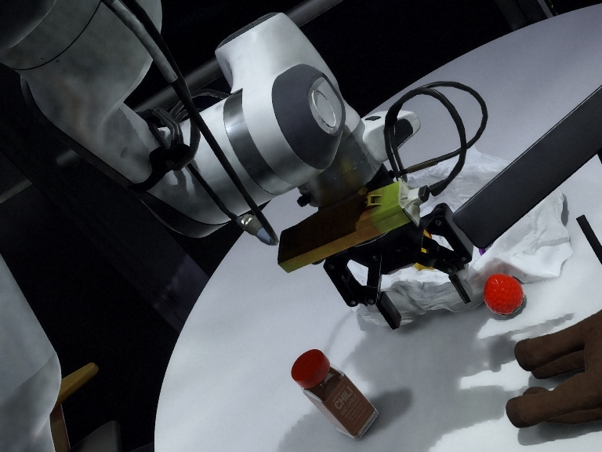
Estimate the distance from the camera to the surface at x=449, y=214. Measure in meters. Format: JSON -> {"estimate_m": 0.921}
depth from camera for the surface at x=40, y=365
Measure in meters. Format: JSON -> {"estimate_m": 0.430}
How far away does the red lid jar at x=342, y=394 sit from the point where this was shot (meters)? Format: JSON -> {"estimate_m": 1.054}
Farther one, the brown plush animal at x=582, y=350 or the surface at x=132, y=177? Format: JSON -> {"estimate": "brown plush animal at x=582, y=350"}
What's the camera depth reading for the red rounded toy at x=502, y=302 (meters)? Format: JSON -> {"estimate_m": 1.056}
